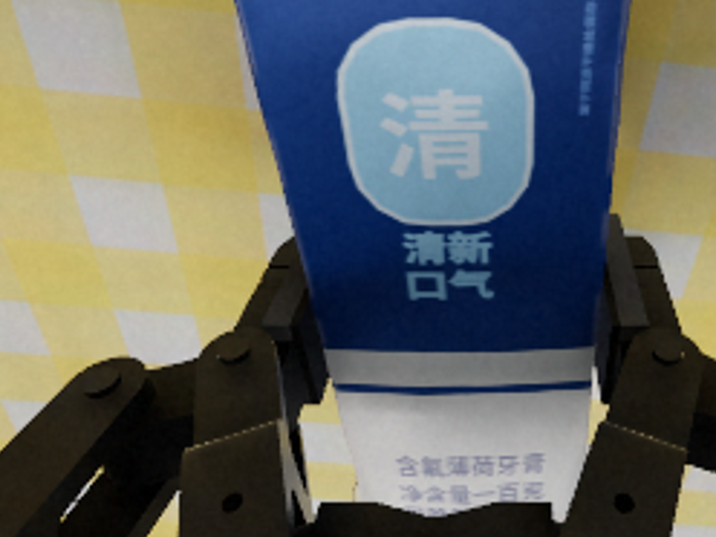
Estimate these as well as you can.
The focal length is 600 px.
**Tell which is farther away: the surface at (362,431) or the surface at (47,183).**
surface at (47,183)

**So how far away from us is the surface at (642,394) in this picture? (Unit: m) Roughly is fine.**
0.09

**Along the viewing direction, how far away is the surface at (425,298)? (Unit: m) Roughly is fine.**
0.11

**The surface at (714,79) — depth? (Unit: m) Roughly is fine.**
0.14

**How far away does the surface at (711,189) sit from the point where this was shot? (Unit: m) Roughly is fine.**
0.16

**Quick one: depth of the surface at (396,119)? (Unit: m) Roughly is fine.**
0.09

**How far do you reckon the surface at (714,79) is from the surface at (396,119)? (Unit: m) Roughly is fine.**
0.10

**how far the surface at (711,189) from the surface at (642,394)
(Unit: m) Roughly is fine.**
0.10

